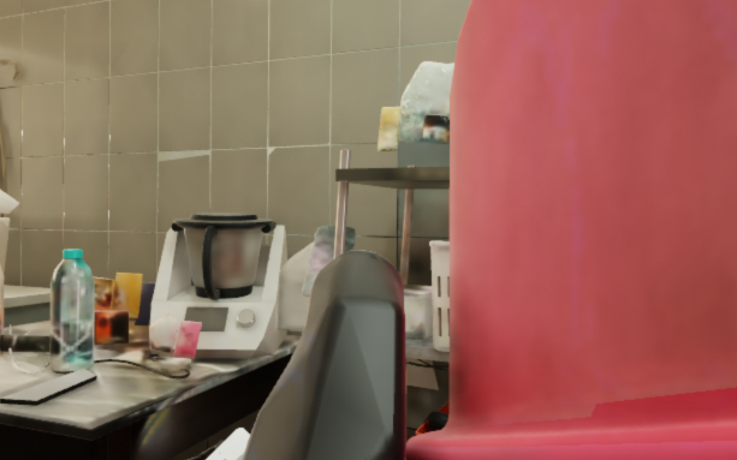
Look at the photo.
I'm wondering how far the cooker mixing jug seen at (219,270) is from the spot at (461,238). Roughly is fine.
147 centimetres
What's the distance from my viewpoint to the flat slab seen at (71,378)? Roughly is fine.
122 centimetres
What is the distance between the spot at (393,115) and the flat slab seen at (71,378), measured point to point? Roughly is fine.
81 centimetres
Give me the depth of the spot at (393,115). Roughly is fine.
120 centimetres
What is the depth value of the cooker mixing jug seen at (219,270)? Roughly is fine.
150 centimetres
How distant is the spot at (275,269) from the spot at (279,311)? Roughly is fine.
11 centimetres
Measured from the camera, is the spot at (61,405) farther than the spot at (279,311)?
no
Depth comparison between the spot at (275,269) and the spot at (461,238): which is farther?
the spot at (275,269)
